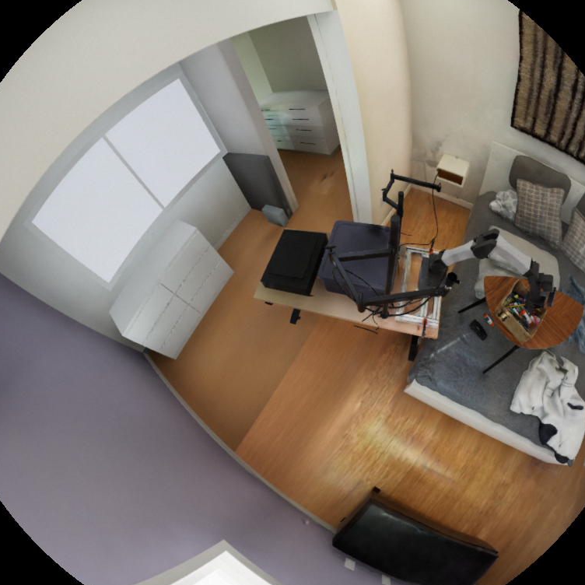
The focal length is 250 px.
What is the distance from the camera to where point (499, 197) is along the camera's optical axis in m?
1.615

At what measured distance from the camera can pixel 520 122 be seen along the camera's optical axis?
108.3cm

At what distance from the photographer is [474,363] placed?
4.137ft

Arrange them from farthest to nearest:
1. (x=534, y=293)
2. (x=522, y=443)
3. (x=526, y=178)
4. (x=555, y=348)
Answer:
(x=526, y=178)
(x=555, y=348)
(x=522, y=443)
(x=534, y=293)

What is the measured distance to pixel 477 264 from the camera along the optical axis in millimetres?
1539

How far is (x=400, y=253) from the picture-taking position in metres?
1.490

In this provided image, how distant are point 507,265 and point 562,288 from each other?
2.429ft

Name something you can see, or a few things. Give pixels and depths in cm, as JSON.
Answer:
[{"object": "patterned cushion", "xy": [534, 201], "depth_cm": 124.8}, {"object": "white jacket", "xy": [544, 383], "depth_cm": 94.0}]

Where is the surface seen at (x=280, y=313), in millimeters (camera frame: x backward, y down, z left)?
(-2366, 204, 115)

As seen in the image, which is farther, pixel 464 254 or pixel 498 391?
pixel 498 391

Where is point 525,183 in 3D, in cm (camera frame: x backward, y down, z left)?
(-128.3, -90.7, -194.6)

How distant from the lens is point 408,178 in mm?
1238

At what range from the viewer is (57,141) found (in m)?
0.314

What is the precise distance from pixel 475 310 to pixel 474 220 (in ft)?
2.974

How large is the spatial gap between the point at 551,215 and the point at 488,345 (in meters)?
1.247

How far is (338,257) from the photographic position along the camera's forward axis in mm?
834

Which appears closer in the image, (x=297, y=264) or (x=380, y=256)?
(x=380, y=256)

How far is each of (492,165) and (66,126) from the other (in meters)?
2.885
